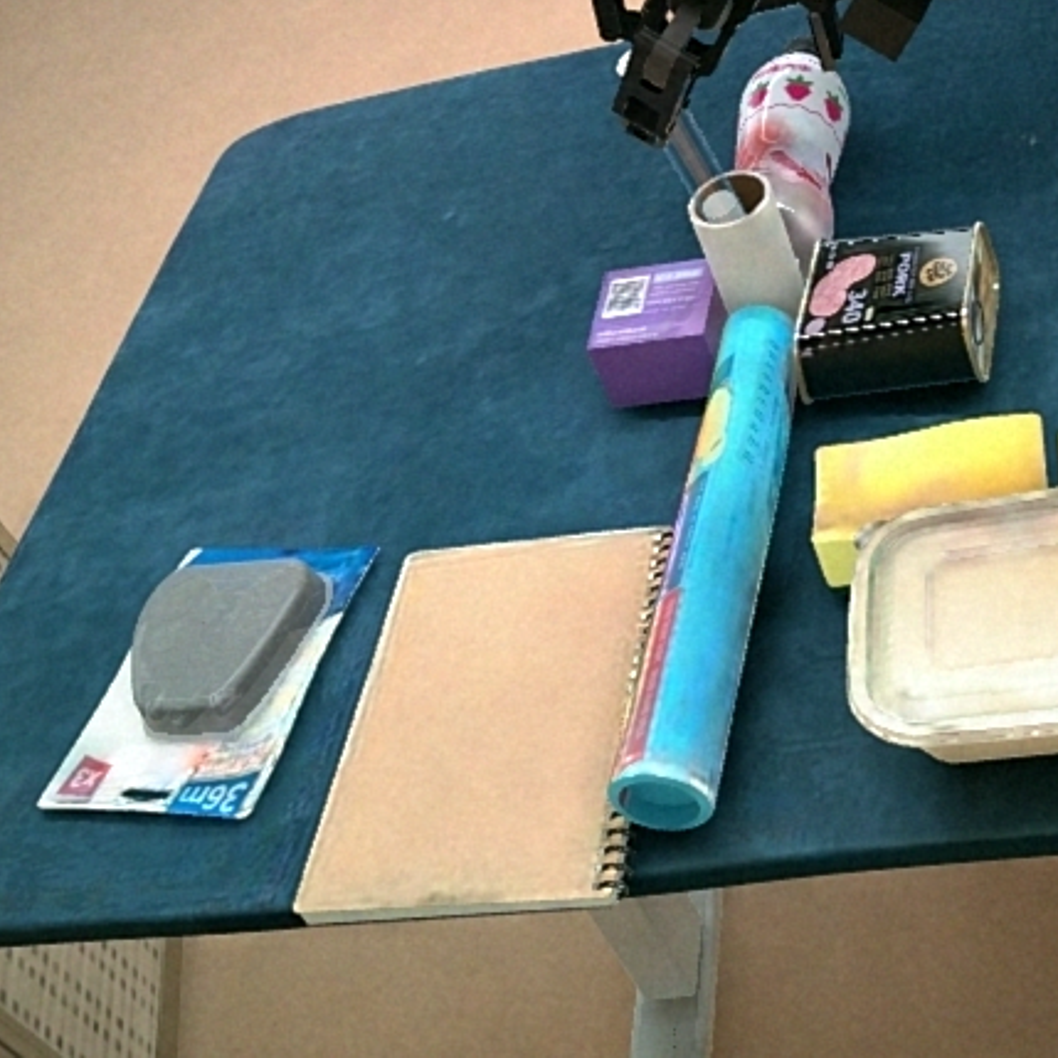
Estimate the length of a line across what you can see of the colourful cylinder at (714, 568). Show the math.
Real span ≈ 4.4 cm
Opposite edges: (668, 557), (759, 579)
Span in the image = √((759 − 668)² + (579 − 557)²) = 94 px
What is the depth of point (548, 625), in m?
0.793
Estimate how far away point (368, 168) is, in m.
1.185
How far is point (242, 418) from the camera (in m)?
1.009
